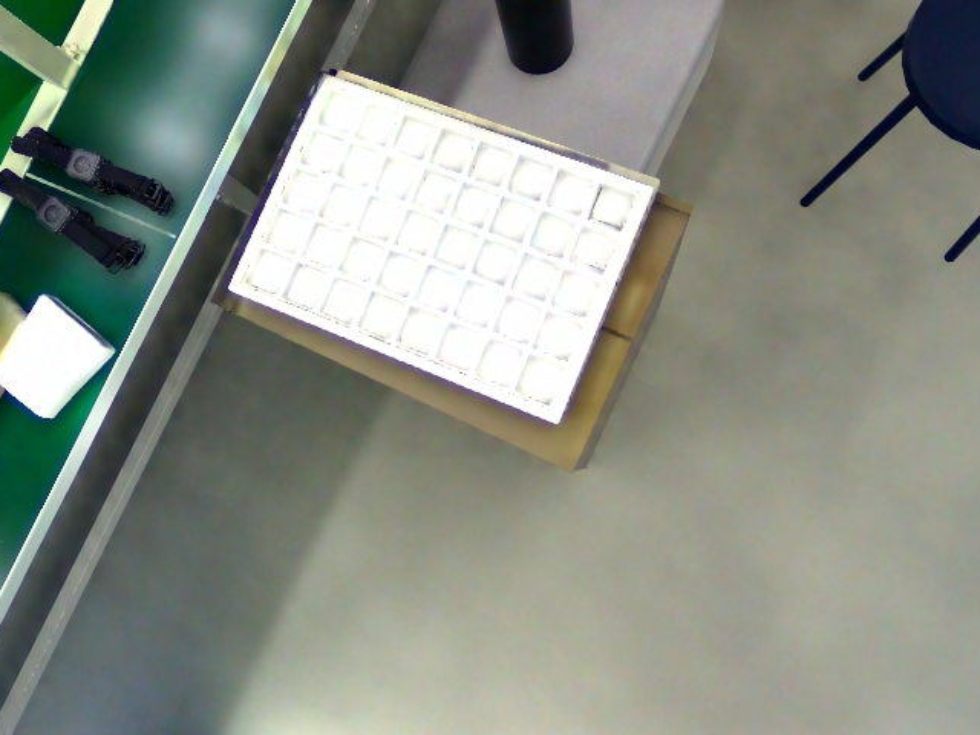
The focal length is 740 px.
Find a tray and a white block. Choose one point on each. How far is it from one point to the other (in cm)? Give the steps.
Tray: at (588, 160), depth ≈ 98.4 cm
White block: at (60, 366), depth ≈ 91.6 cm
Difference in the image plane ≈ 72.2 cm
Depth difference = 98.4 − 91.6 = 6.8 cm
Straight-line distance = √(difference in the image plane² + depth difference²) = √(72.2² + 6.8²) = 72.5 cm
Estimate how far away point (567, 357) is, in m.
0.958
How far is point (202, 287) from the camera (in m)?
1.756
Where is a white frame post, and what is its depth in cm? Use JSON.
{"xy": [23, 46], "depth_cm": 90.6}
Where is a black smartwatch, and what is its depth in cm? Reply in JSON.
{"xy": [45, 204], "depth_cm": 92.0}
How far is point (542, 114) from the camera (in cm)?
139.7
